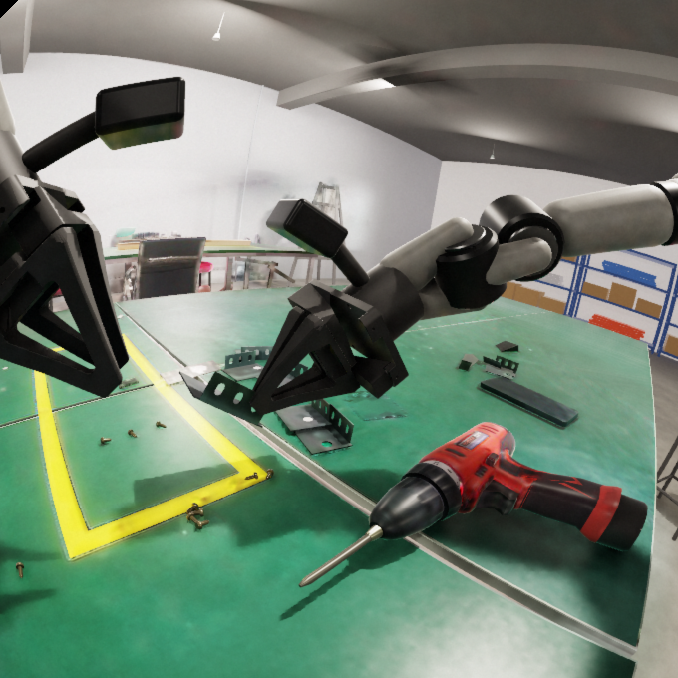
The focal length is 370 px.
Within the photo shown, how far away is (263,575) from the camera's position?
21.0 cm

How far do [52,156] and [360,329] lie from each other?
226 millimetres

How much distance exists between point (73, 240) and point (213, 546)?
215 mm

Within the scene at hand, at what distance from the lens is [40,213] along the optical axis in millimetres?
114

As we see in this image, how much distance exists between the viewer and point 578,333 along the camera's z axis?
4.313 ft

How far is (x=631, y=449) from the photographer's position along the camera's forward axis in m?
0.40

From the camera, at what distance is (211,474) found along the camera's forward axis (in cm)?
31.3

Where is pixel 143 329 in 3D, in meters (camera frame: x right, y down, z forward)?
(-0.423, -0.032, 0.736)

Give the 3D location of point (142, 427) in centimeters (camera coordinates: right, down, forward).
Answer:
(-22.5, 9.1, 37.6)

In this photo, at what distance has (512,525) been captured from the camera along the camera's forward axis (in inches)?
10.36

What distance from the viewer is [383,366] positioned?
10.30 inches

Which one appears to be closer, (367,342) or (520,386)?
(367,342)

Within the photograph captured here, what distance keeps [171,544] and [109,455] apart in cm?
14.7

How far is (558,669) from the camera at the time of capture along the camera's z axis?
0.424 feet

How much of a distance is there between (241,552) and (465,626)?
0.527 feet

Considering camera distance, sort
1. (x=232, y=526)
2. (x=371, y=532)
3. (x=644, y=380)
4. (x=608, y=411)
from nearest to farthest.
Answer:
1. (x=371, y=532)
2. (x=232, y=526)
3. (x=608, y=411)
4. (x=644, y=380)

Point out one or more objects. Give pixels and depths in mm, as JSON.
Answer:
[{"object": "red cordless drill", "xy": [608, 513], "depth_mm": 216}, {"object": "black bracket plate", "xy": [241, 411], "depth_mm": 266}]

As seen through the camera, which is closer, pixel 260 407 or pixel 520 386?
pixel 260 407
